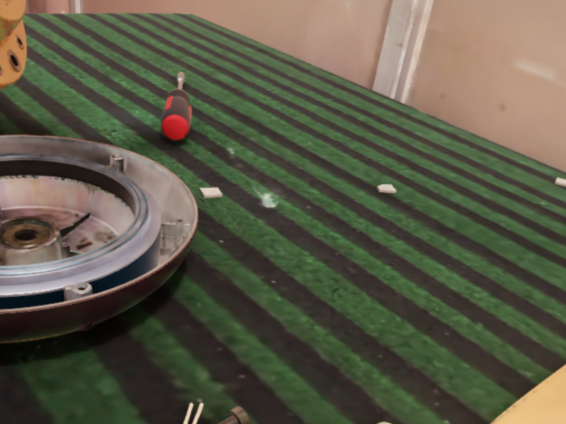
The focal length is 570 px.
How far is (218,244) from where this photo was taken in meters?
0.405

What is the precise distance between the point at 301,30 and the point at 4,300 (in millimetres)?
874

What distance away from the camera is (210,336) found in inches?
12.60

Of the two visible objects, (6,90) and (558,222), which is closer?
(558,222)

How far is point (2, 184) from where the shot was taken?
0.383m

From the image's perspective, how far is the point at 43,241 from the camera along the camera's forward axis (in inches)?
13.24

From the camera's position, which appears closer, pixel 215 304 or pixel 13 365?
pixel 13 365

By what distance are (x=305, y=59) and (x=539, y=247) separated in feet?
2.224

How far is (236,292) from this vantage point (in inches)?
14.13

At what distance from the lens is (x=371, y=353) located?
0.326 meters

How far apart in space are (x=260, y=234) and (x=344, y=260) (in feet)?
0.217

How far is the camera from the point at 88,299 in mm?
265

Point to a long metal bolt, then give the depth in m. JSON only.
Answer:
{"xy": [240, 415], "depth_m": 0.259}

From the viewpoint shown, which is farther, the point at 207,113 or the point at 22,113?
the point at 207,113

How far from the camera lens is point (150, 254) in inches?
12.87

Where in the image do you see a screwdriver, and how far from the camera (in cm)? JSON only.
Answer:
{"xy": [178, 120], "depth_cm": 53.3}

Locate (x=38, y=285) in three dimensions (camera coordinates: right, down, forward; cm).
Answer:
(-11.7, 3.5, 27.7)

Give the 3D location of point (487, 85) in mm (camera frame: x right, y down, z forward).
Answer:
(277, -171, 781)

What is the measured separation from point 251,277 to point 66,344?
12.3 cm
